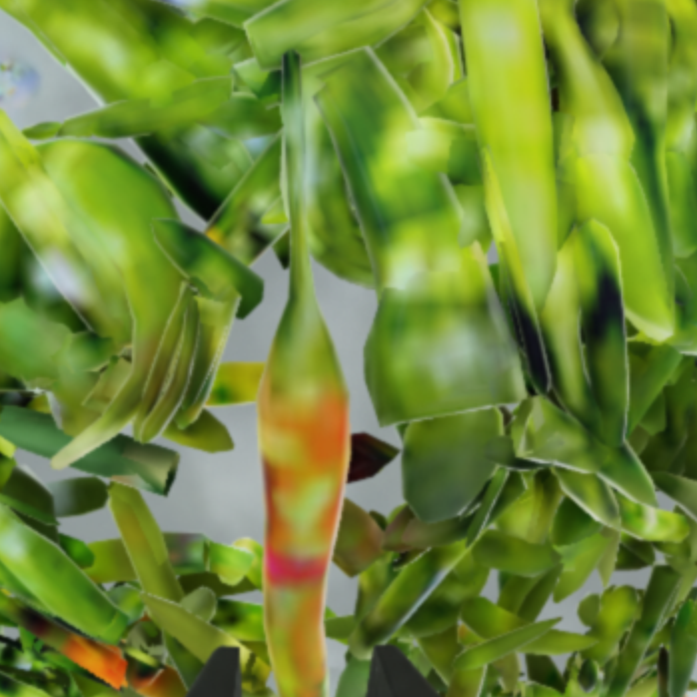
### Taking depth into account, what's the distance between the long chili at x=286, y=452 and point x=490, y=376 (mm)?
26 millimetres.

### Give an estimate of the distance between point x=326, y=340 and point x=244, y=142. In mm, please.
34 millimetres.

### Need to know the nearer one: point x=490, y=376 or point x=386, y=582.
Point x=490, y=376.

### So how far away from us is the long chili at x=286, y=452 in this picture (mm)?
76 millimetres.

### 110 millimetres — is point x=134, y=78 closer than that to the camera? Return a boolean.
True

